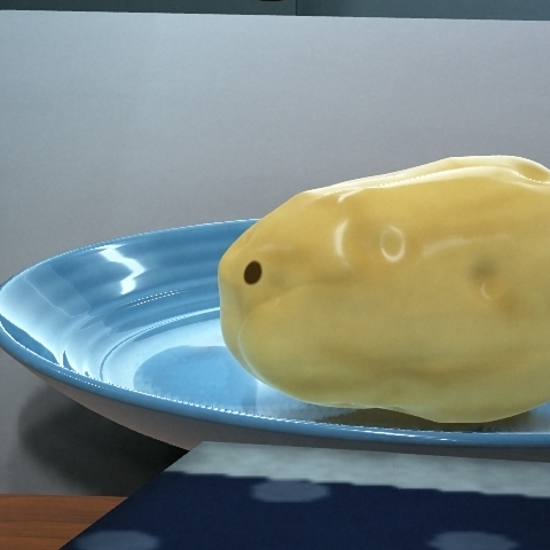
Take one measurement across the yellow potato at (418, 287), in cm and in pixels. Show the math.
Actual size ≈ 5.4 cm
Opposite edges: (418, 166), (418, 416)
Apparent size = 416 - 166 = 250 px
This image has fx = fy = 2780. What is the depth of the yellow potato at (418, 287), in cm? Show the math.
Distance = focal length * actual size / apparent size = 2780 * 5.4 / 250 = 60.0 cm
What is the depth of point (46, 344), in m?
0.586
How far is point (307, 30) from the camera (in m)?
1.233
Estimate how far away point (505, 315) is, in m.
0.571
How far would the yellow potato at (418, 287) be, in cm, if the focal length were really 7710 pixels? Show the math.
Distance = focal length * actual size / apparent size = 7710 * 5.4 / 250 = 166.5 cm
